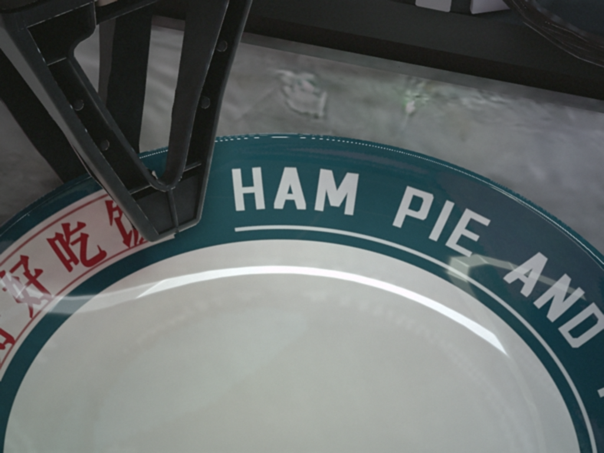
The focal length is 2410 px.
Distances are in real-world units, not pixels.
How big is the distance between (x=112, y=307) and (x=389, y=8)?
0.387 ft

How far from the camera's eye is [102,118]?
540 mm

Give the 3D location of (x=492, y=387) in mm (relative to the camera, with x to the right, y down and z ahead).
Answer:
(44, 37, 560)

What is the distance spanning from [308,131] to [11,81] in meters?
0.09

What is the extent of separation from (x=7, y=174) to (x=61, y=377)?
7.2 centimetres

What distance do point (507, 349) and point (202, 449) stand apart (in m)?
0.08

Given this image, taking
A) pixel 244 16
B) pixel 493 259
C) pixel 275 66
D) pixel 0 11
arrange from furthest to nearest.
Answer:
pixel 275 66 → pixel 493 259 → pixel 244 16 → pixel 0 11

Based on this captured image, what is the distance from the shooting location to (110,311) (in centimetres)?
56.7

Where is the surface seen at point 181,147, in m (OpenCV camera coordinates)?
(-0.028, -0.018, 0.555)

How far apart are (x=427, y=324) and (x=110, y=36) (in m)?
0.10

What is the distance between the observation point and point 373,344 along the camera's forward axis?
56.7cm

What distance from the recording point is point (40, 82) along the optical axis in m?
0.52

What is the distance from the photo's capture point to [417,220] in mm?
585

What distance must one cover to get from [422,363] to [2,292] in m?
0.10

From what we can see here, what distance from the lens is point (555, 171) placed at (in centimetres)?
61.6

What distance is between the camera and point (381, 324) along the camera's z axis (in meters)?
0.57

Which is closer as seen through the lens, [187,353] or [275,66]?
[187,353]

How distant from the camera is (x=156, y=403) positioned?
55.1 cm

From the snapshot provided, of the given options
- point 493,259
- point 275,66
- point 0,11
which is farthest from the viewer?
point 275,66

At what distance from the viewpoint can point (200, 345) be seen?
0.56 metres

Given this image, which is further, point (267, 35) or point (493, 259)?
point (267, 35)

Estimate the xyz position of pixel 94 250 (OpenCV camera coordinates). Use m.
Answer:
(-0.049, 0.006, 0.573)
